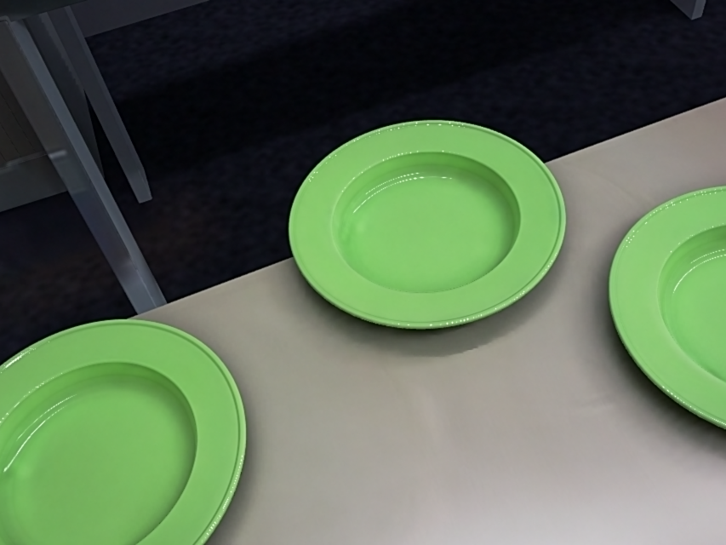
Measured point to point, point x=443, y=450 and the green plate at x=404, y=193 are 13.7cm apart.
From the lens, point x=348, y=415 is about 33.1cm away.
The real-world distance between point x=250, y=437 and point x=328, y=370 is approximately 4.3cm.
